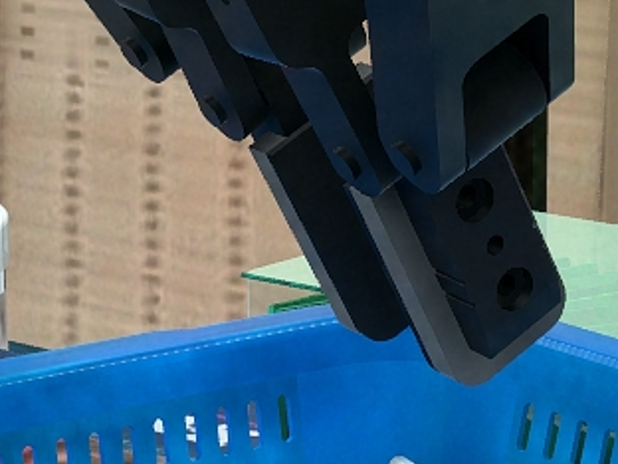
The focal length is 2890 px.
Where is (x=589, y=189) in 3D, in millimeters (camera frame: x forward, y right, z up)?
(1527, 148, 23)

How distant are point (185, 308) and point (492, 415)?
114.6cm

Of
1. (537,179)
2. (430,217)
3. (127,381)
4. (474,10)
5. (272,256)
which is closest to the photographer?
(474,10)

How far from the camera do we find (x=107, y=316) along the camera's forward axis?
1.758 meters

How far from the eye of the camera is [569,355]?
0.562 m

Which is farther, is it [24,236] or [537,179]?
[24,236]

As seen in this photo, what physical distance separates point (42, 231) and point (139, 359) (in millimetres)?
1232

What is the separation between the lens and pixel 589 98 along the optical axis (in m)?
1.517

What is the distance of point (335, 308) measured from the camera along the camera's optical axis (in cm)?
43.4

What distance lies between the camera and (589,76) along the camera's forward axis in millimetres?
1515

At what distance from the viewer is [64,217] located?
1.765 m

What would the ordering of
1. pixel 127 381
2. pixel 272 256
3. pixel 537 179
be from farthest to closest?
1. pixel 272 256
2. pixel 537 179
3. pixel 127 381

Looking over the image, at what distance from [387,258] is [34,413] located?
0.497 ft

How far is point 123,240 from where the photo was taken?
5.703 feet

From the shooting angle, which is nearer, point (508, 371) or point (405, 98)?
point (405, 98)

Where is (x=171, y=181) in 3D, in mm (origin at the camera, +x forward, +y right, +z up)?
(1706, -81, 30)

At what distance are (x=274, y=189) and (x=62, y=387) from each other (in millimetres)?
131

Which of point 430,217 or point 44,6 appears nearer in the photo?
point 430,217

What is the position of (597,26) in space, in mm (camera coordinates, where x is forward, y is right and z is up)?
(1507, 151, 107)

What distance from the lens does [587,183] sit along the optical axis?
5.009 ft

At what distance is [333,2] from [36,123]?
4.588ft

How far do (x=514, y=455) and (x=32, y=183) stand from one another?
122.5 centimetres

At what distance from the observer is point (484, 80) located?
1.219 feet
